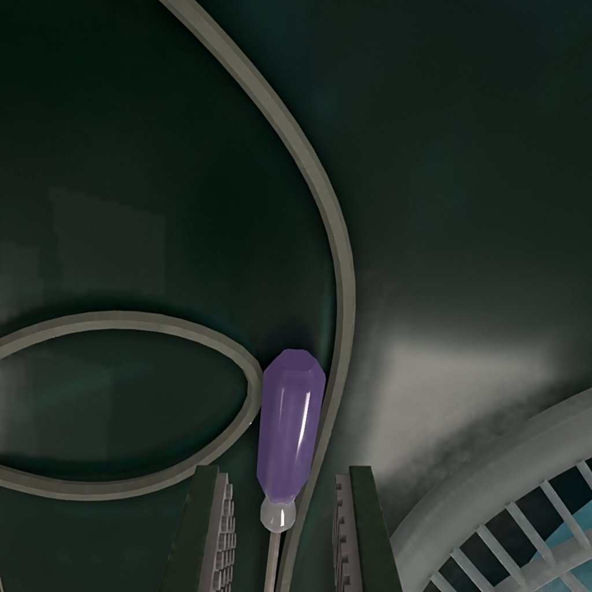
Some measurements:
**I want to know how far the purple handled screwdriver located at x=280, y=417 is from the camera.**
142 millimetres

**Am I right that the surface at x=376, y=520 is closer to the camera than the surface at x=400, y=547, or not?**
Yes

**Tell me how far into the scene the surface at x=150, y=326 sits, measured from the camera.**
139 millimetres

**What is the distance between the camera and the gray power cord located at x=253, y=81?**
114 millimetres

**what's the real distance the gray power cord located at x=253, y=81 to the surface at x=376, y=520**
91 millimetres

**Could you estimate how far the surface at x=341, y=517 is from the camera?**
109 millimetres

